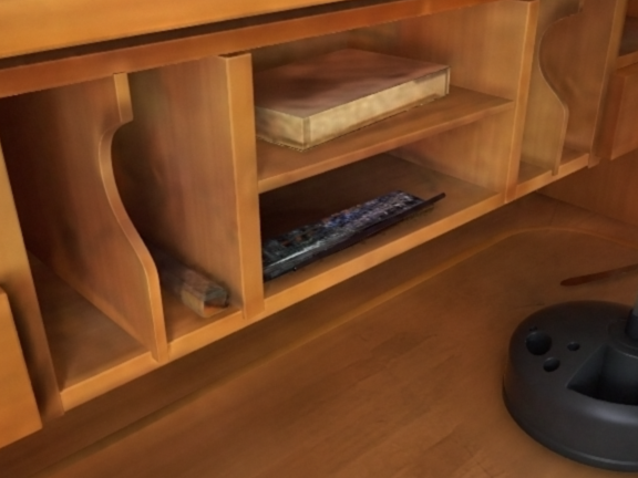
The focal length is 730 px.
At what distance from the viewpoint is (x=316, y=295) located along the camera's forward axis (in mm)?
793

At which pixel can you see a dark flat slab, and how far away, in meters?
(359, 218), 0.563 meters

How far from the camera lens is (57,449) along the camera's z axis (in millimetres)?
586

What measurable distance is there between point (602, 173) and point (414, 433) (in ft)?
1.710

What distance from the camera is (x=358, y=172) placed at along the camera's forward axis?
678 millimetres

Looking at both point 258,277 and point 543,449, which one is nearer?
point 258,277

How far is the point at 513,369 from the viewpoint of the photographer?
1.970 ft

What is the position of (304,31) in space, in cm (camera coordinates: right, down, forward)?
(-0.8, -11.8, 41.8)

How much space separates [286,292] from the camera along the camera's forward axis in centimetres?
48.9

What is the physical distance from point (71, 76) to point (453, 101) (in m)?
0.339

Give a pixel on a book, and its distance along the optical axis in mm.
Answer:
[301,114], 482 mm

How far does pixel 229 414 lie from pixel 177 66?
1.030 feet

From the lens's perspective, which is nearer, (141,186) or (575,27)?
(141,186)

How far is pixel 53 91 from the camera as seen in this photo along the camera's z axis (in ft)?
1.345

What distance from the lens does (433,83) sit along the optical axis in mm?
582

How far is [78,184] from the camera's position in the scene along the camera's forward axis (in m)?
0.428

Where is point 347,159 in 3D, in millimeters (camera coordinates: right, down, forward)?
(19, -52, 483)

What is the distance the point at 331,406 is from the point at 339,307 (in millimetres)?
162

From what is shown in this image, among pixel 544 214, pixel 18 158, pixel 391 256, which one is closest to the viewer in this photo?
pixel 18 158

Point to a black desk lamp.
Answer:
(563, 386)
